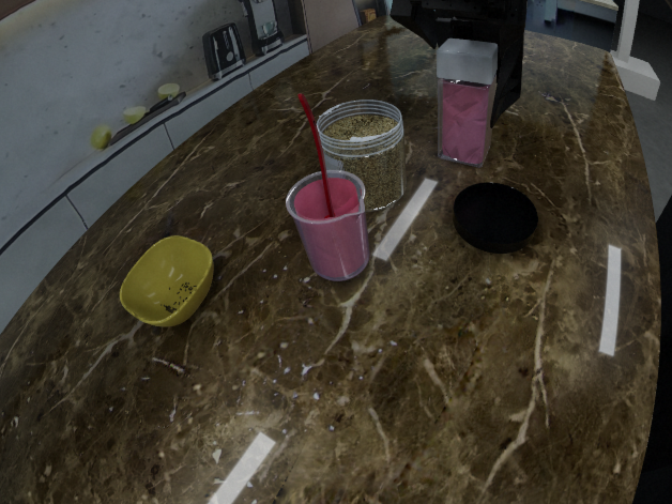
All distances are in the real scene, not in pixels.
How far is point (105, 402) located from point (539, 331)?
39.1 cm

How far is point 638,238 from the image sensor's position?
0.28 metres

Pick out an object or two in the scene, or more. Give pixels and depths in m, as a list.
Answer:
- red spoon (306, 108): 0.240 m
- pink airtight container (459, 127): 0.352 m
- pink measuring cup (335, 237): 0.260 m
- yellow bowl (155, 277): 0.330 m

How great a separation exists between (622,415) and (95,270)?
573 mm

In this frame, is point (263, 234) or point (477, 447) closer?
point (477, 447)

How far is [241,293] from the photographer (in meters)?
0.32

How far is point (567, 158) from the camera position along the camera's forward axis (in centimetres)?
37.1

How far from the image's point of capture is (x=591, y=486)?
16.0cm

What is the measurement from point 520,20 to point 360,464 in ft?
1.17

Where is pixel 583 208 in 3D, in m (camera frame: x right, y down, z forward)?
(0.271, -0.048, 0.317)

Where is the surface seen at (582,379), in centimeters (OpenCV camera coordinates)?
(19.0, 9.8, 21.2)

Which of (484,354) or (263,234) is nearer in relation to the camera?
(484,354)

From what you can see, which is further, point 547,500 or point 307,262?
point 307,262

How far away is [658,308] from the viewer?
226mm

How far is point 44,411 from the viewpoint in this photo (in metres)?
0.26

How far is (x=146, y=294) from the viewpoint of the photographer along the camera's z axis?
31.9 centimetres

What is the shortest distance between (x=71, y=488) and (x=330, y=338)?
0.29 m

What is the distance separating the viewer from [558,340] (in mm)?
237
